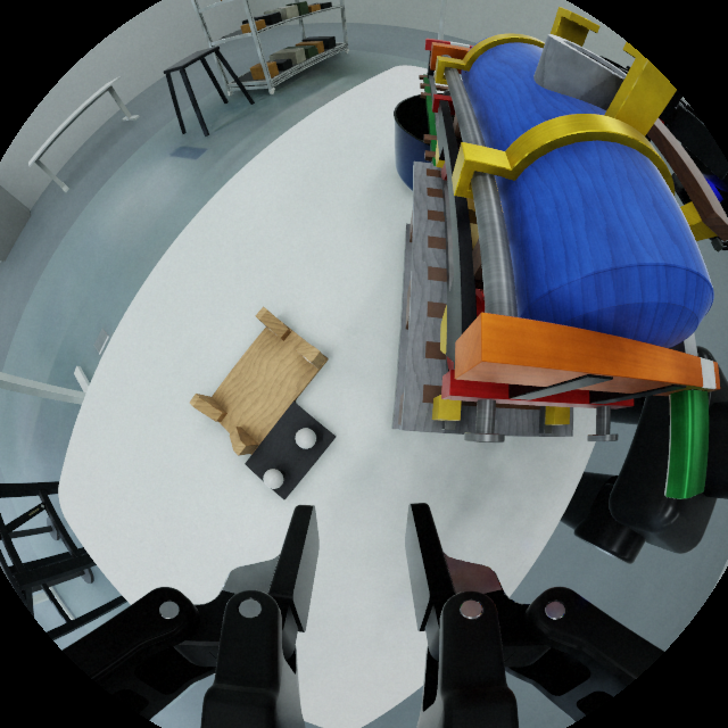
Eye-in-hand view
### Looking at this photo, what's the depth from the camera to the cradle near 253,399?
262 mm

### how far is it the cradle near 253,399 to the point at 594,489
488 mm

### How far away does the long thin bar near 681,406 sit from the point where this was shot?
51 mm

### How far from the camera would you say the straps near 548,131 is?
48 mm

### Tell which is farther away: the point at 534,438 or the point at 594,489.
the point at 594,489

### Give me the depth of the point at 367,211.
312 mm

